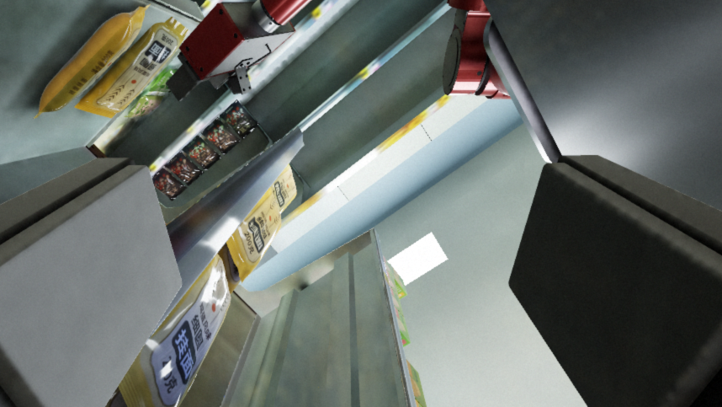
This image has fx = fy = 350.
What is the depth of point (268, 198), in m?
0.570
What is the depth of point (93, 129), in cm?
76.6
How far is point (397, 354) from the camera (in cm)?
45.8
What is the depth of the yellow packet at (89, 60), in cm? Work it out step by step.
Actual span ≈ 22.9 cm
Edge pixels: (33, 117), (143, 7)
Span in the image = √((143 - 33)² + (117 - 7)²) = 156 px
Depth = focal length · actual span / span in the image = 350 · 22.9 / 156 = 51.4 cm
